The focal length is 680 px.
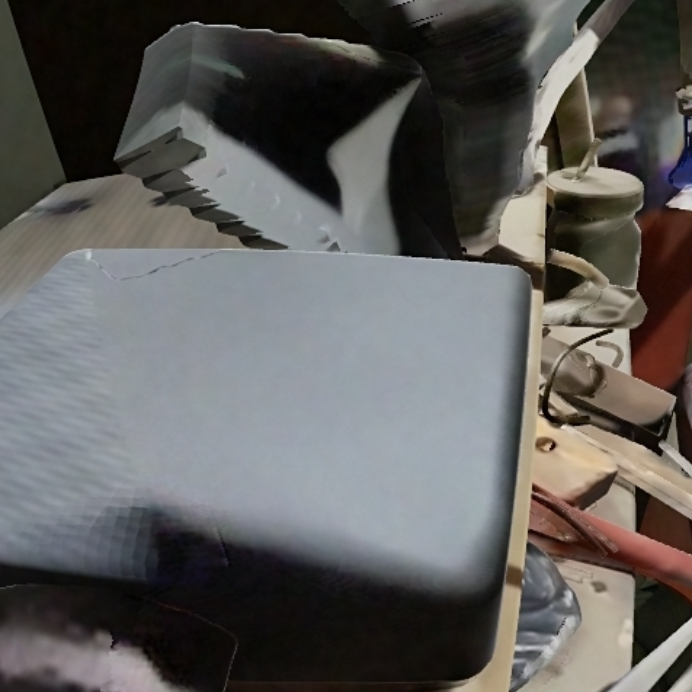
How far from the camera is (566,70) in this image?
0.41 meters

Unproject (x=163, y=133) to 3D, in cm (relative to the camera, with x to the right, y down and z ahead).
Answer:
(-5.7, -6.9, 20.6)

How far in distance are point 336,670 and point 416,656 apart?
0.073ft

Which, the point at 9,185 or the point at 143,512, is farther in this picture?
the point at 9,185

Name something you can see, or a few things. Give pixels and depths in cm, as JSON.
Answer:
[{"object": "large grey container", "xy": [314, 502], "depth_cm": 15.8}, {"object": "grey sheet-metal scrap", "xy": [433, 159], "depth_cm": 32.5}]

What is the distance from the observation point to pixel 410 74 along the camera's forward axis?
273 mm

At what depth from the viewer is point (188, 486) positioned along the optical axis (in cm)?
16.1

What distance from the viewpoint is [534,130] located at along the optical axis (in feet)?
1.44

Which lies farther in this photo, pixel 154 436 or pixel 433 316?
pixel 433 316

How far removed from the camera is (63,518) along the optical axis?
0.498 ft

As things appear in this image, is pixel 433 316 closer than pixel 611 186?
Yes

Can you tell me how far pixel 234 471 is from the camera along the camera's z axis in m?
0.17

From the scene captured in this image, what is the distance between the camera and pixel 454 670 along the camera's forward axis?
15.5 cm

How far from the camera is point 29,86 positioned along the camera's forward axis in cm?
104.8

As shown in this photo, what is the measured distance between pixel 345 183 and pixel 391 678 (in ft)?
0.63

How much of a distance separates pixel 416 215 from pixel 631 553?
19.6 centimetres

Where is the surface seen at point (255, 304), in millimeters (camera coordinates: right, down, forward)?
(-30, -14, 224)

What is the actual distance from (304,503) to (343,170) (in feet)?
0.54
